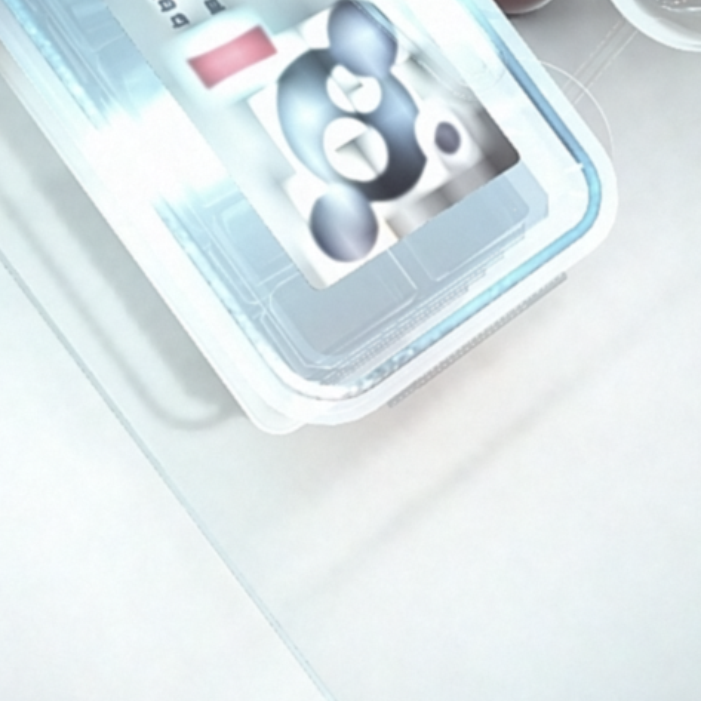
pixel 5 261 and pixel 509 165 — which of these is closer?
pixel 509 165

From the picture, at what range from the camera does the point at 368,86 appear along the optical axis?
0.25m

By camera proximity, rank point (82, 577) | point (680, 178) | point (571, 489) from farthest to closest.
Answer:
point (680, 178)
point (571, 489)
point (82, 577)

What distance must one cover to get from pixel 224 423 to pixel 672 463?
0.625 ft

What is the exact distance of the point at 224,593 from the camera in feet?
1.00

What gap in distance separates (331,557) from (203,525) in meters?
0.05

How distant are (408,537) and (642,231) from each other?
18.0cm

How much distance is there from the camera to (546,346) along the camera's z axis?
36.0cm

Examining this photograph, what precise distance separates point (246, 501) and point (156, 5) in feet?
0.56

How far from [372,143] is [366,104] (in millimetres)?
12

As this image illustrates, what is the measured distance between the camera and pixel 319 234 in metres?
0.23

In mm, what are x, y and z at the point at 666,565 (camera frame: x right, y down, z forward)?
(131, 89, 346)

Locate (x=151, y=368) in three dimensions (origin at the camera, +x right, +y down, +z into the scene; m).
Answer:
(-0.073, 0.007, 0.321)

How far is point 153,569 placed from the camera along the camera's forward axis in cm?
30.2

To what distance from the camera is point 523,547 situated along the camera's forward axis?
33.4 cm

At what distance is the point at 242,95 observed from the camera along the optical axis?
23.8 cm

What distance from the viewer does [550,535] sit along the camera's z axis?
1.109ft

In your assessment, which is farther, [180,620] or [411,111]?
[180,620]

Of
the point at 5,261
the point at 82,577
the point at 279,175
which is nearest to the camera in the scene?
the point at 279,175

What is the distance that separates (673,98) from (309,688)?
0.32 m

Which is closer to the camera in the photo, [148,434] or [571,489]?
[148,434]

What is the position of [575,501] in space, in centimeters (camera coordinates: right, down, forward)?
(9.3, 6.2, 34.4)

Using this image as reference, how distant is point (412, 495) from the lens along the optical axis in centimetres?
33.0
